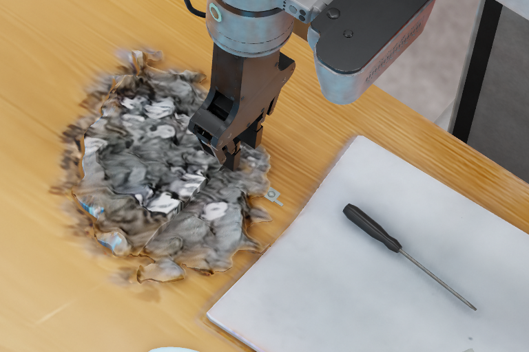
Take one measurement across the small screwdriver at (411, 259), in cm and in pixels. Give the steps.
Actual span: about 11.6 cm
Opposite edges: (345, 207), (475, 310)
Span in pixels = sqrt((475 - 345)^2 + (310 - 207)^2) = 166 px
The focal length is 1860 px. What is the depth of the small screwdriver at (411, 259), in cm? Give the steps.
Distance from the camera = focal length * actual span / span in pixels = 1860 * 11.6 / 166 = 130.0 cm
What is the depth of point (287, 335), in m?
1.244
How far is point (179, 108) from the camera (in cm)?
134.8
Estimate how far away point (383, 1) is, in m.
1.121
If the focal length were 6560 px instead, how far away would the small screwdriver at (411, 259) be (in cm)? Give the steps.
Distance from the camera = focal length * actual span / span in pixels = 6560 * 11.6 / 166 = 458.4 cm
